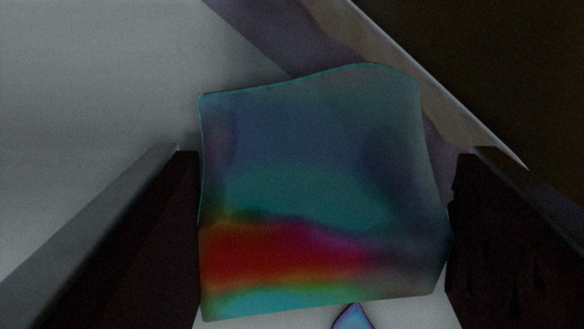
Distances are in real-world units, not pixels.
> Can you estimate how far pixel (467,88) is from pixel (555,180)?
roughly 1.7in
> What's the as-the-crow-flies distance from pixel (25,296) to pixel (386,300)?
roughly 3.2in
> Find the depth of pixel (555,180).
roughly 6.7in
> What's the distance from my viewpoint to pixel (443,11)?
roughly 6.0in
